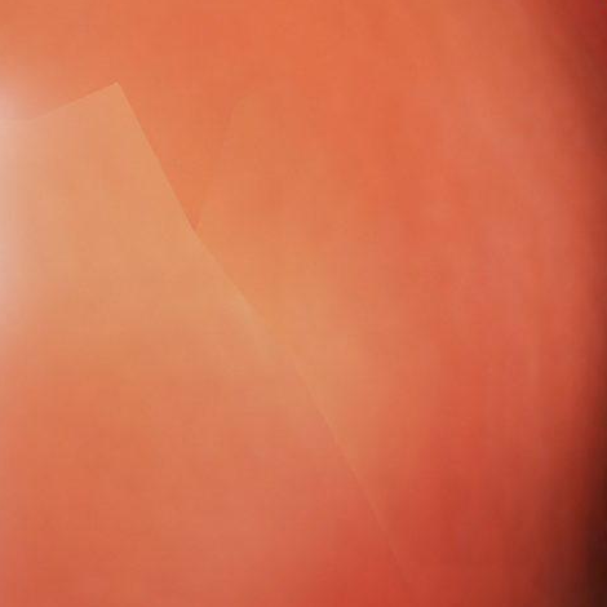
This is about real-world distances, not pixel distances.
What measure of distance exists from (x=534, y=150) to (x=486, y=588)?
0.018 m

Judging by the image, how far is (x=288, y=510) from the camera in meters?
0.027

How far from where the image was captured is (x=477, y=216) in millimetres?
30

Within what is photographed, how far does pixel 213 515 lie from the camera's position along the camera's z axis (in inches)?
1.04

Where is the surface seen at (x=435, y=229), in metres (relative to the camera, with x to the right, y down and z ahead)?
(0.005, -0.003, 0.029)

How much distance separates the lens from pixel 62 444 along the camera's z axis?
0.085ft

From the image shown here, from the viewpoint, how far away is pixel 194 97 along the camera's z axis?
0.089ft

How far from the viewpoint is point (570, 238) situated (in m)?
0.032

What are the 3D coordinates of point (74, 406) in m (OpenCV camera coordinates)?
(-0.008, 0.004, 0.026)

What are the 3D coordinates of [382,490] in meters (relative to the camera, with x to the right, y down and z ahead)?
(0.003, 0.007, 0.028)

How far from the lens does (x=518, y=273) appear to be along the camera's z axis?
0.100 ft

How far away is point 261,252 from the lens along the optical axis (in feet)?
0.088

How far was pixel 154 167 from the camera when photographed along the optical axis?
0.027 meters
